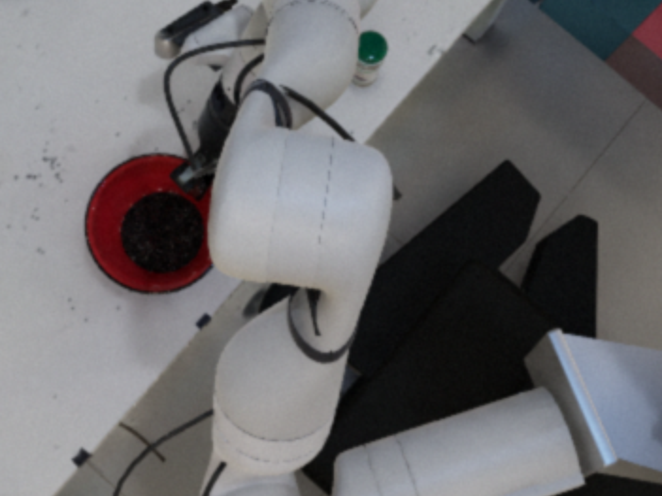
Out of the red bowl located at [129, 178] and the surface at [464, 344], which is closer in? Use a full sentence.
Depth-wise, of the red bowl located at [129, 178] and the surface at [464, 344], the nearer is the red bowl located at [129, 178].
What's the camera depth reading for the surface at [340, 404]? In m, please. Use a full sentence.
The z-distance from the camera to the surface at [340, 404] is 1.65 meters.
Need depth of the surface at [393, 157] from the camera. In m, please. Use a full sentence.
The camera depth at the surface at [393, 157] is 1.82 meters.
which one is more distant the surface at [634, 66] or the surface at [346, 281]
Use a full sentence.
Measured from the camera, the farther of the surface at [634, 66] and the surface at [346, 281] is the surface at [634, 66].
